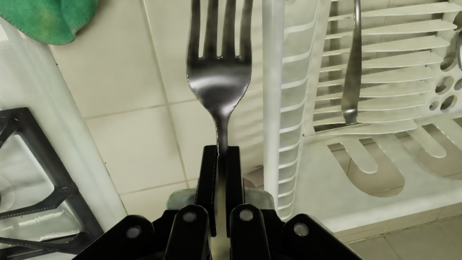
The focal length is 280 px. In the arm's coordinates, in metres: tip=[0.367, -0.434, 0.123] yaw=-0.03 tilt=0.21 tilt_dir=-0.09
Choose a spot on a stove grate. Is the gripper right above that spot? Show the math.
Stove grate: at (43, 151)
Where the gripper would land: (193, 56)
Error right in the picture ≈ -0.159 m
Error up in the picture ≈ -0.091 m
Picture right, in the arm's axes = (cos(yaw), sin(yaw)) = (cos(-0.03), sin(-0.03)) = (1.000, -0.030)
Picture up, in the arm's axes = (-sin(yaw), cos(yaw)) = (0.030, 1.000)
Move = error right × picture right + error up × picture up = -0.159 × (1.000, -0.030) + (-0.091) × (0.030, 1.000) = (-0.162, -0.086) m
New position = tip + move = (0.367, -0.434) + (-0.162, -0.086) = (0.205, -0.520) m
Distance to move = √((-0.162)² + (-0.086)²) = 0.183 m
Lined up (within 0.02 m)? 0.183 ≥ 0.02, so no
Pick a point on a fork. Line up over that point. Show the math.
Fork: at (348, 105)
Where the gripper would land: (193, 56)
Error right in the picture ≈ 0.155 m
Error up in the picture ≈ -0.057 m
Picture right, in the arm's axes = (cos(yaw), sin(yaw)) = (cos(-0.03), sin(-0.03)) = (1.000, -0.030)
Picture up, in the arm's axes = (-sin(yaw), cos(yaw)) = (0.030, 1.000)
Move = error right × picture right + error up × picture up = 0.155 × (1.000, -0.030) + (-0.057) × (0.030, 1.000) = (0.153, -0.062) m
New position = tip + move = (0.367, -0.434) + (0.153, -0.062) = (0.520, -0.496) m
Distance to move = √(0.153² + (-0.062)²) = 0.165 m
Lined up before the move (within 0.02 m)? 0.165 ≥ 0.02, so no
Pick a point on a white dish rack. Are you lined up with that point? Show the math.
White dish rack: at (317, 192)
Where the gripper would land: (193, 56)
Error right in the picture ≈ 0.103 m
Error up in the picture ≈ -0.115 m
Picture right, in the arm's axes = (cos(yaw), sin(yaw)) = (cos(-0.03), sin(-0.03)) = (1.000, -0.030)
Picture up, in the arm's axes = (-sin(yaw), cos(yaw)) = (0.030, 1.000)
Move = error right × picture right + error up × picture up = 0.103 × (1.000, -0.030) + (-0.115) × (0.030, 1.000) = (0.100, -0.118) m
New position = tip + move = (0.367, -0.434) + (0.100, -0.118) = (0.467, -0.552) m
Distance to move = √(0.100² + (-0.118)²) = 0.155 m
Lined up (within 0.02 m)? 0.155 ≥ 0.02, so no
